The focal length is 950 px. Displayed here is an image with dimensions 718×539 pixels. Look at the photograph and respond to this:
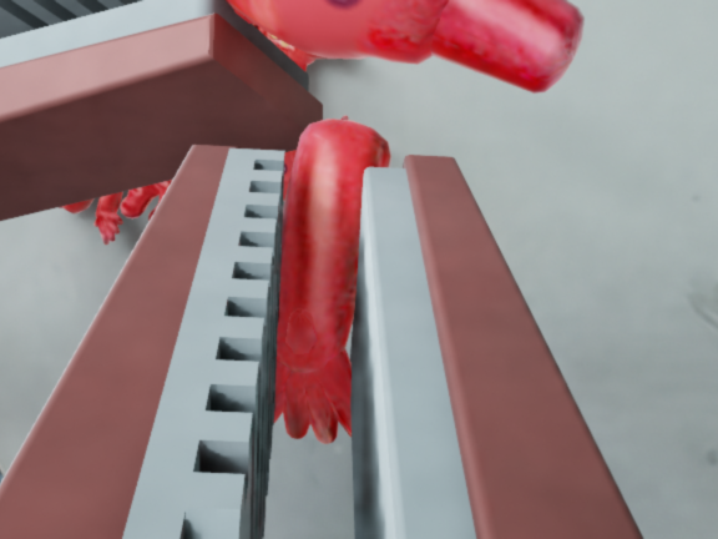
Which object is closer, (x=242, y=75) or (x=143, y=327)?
(x=143, y=327)

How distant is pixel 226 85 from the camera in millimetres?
75

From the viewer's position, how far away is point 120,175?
0.092 meters

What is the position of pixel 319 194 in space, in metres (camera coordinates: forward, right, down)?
(0.071, -0.003, -0.006)

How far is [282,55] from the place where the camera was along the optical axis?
8.4 cm

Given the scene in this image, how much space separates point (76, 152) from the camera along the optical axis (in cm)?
8.6

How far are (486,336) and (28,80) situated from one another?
0.049m

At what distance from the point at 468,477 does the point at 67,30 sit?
0.057 metres

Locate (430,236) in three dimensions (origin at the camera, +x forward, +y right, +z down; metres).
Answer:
(0.058, 0.004, -0.002)

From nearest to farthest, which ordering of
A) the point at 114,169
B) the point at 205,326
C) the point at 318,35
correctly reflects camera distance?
the point at 205,326
the point at 318,35
the point at 114,169

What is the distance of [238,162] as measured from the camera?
66 mm

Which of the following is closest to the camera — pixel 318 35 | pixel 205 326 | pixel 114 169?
pixel 205 326

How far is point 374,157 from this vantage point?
7.1 cm

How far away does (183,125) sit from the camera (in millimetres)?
82

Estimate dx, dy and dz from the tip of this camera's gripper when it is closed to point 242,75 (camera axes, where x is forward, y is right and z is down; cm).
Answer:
(0.1, -0.6, -1.5)

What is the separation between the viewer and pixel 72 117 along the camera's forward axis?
7.9cm

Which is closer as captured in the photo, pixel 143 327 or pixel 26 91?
pixel 143 327

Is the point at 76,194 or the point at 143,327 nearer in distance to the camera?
the point at 143,327

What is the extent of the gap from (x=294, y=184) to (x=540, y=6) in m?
0.022

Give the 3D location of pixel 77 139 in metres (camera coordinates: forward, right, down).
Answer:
(0.083, -0.025, -0.011)

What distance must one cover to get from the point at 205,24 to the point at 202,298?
0.101 feet

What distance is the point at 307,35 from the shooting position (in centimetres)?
7.0

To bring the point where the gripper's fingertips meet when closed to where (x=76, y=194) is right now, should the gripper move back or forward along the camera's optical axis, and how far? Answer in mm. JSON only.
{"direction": "forward", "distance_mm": 21}

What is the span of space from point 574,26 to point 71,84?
39mm

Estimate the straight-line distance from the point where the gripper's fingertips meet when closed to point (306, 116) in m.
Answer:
0.017
